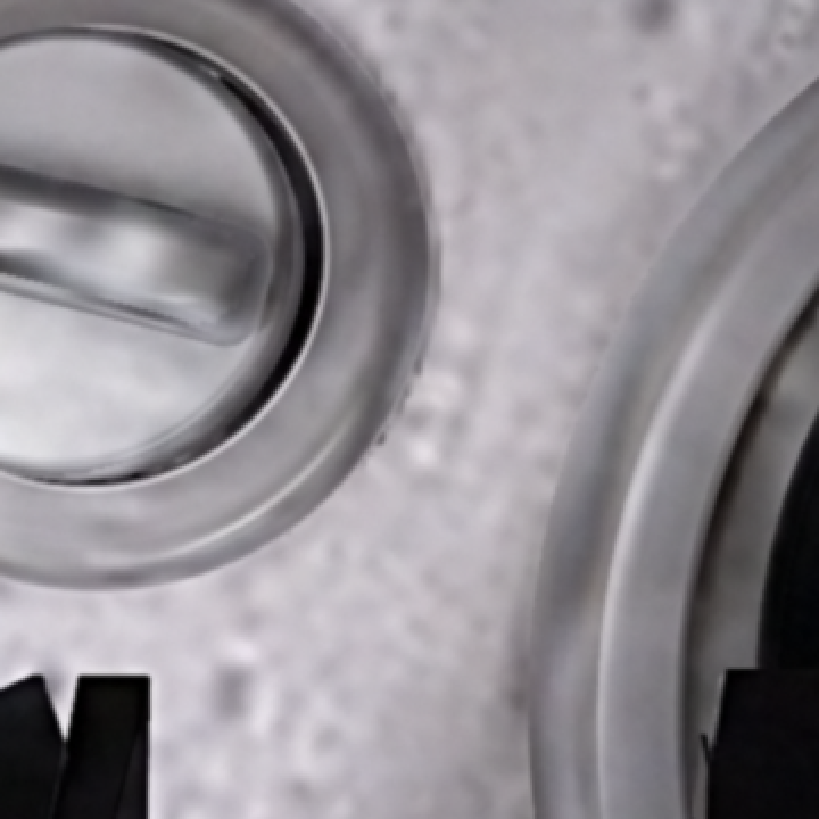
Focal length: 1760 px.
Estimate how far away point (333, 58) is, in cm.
14.9
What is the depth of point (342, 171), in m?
0.146
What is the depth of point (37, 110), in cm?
14.0
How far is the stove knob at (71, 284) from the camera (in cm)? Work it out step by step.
Real size ≈ 3.6 cm
Endpoints: (71, 27), (71, 480)
Size in the image = 480 - 27 = 453 px
Depth = focal length · real size / size in the image = 1760 · 3.6 / 453 = 14.0 cm
